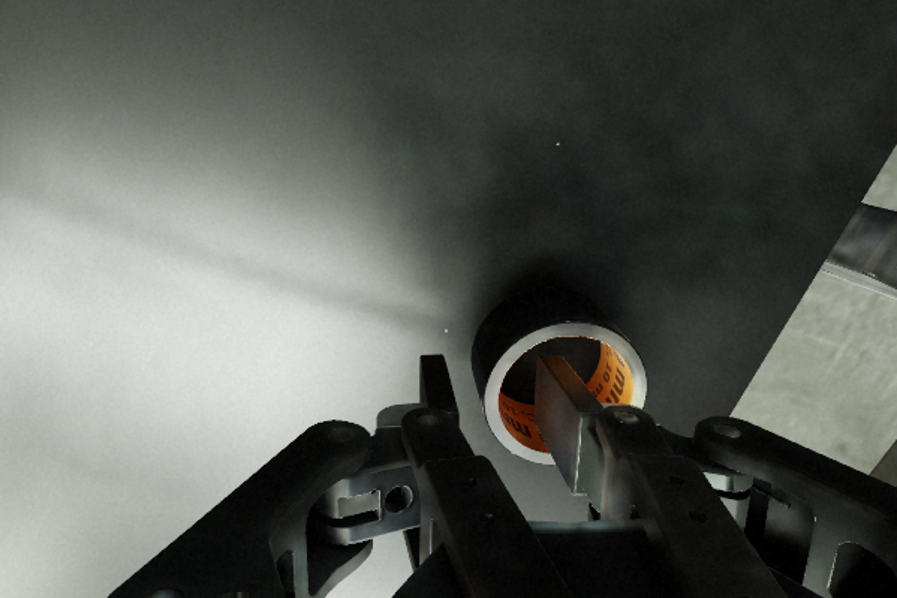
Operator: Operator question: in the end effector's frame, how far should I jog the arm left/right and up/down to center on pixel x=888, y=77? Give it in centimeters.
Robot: Right by 11.1 centimetres, up by 8.7 centimetres.
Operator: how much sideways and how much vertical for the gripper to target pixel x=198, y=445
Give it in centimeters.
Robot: Left by 9.3 centimetres, down by 3.1 centimetres.
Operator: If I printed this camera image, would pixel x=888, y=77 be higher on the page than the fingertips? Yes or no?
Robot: Yes.
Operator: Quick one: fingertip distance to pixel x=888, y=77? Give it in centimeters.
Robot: Approx. 14.1 centimetres.
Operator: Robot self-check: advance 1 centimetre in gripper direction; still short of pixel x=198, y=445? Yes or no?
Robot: Yes.
